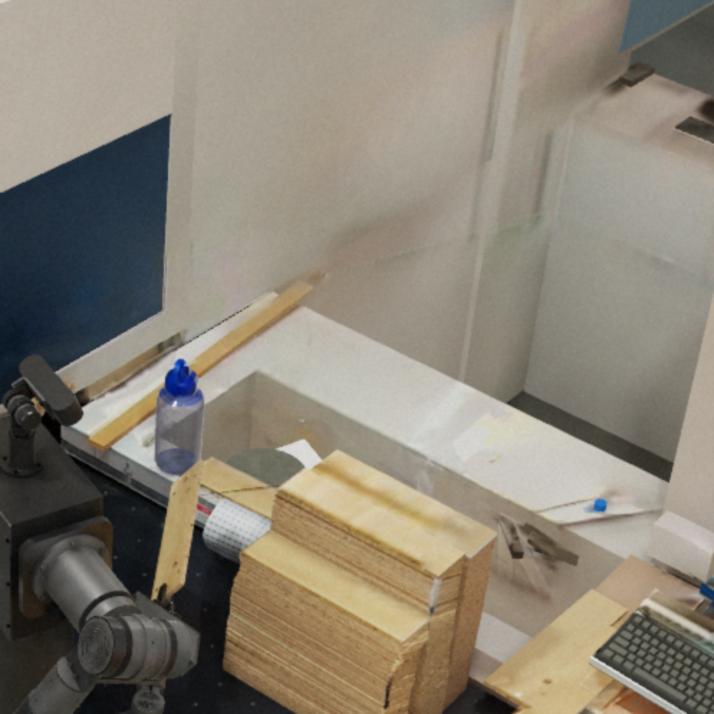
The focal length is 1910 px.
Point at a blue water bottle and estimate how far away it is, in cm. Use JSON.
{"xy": [186, 413], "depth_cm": 404.7}
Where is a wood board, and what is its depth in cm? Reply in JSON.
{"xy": [184, 504], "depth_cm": 378.0}
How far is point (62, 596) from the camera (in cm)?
310.6
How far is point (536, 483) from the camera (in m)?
4.288
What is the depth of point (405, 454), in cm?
434.7
